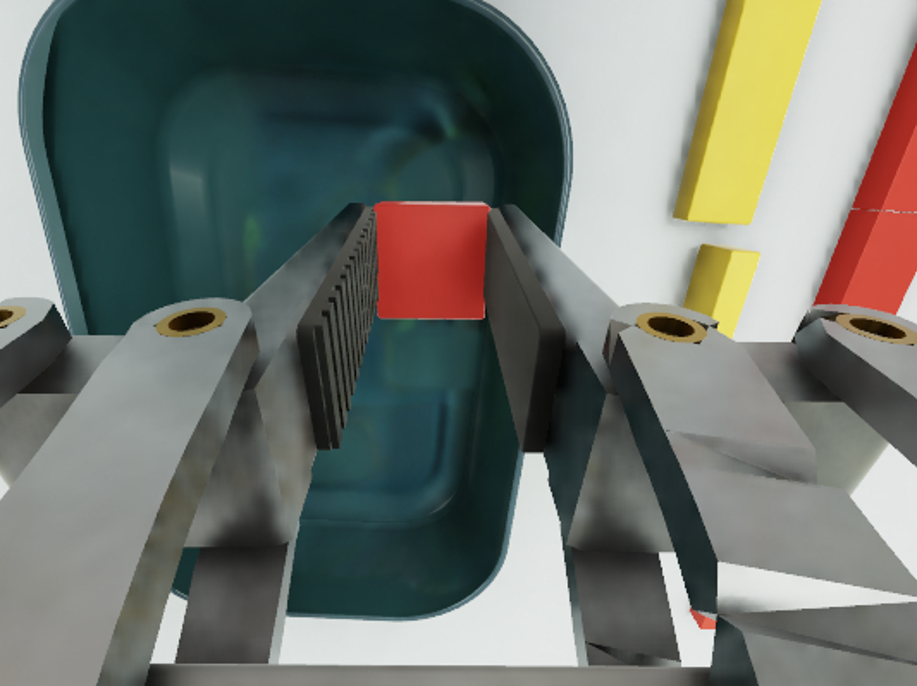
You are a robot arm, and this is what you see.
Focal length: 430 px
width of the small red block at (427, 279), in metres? It measures about 0.026 metres.
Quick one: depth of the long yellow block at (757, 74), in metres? About 0.159 metres from the camera.
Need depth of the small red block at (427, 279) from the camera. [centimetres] Maybe 10.6 centimetres.
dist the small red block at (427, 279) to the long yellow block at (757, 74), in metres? Looks like 0.157 metres.
